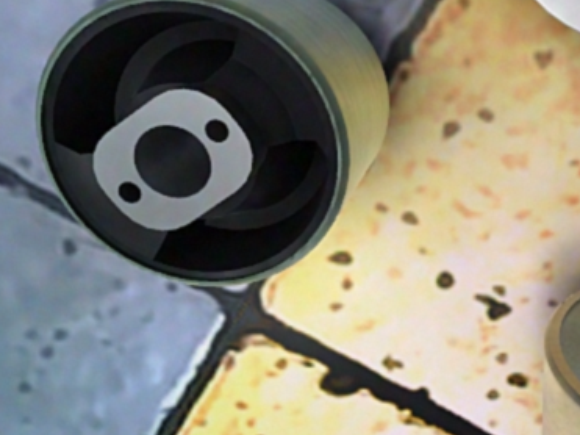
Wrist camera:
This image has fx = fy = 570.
Between point x=568, y=291 and the greenish-grey cylinder at x=175, y=138, the distance is 12.0 cm.
In camera coordinates, point x=91, y=287 has a depth of 21.9 cm.
The distance between the lens and the greenish-grey cylinder at x=175, y=138 is 13.5 cm.
Looking through the camera, point x=346, y=370 is about 20.4 cm away.
For point x=168, y=316 versus point x=466, y=150, the deeper object is point x=168, y=316.
